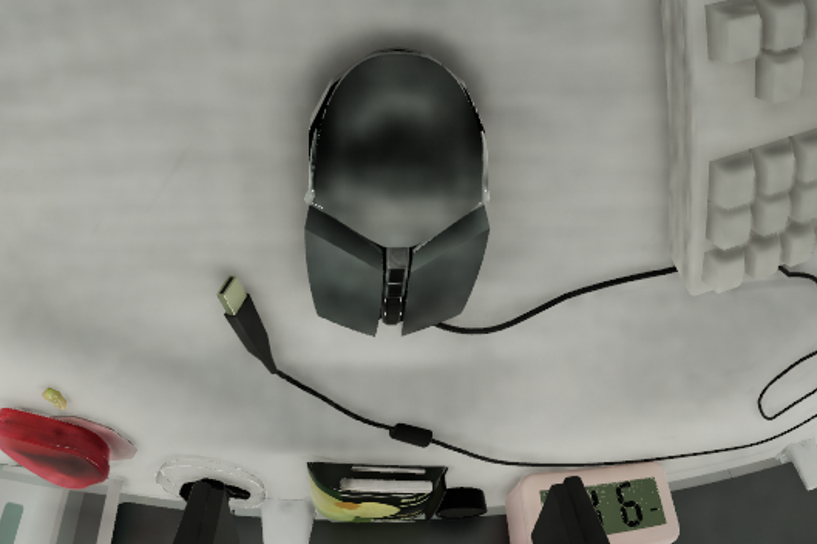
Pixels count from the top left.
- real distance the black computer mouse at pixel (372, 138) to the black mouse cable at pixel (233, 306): 4.3 inches
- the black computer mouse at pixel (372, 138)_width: 2.2 inches
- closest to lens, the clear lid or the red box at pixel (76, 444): The red box
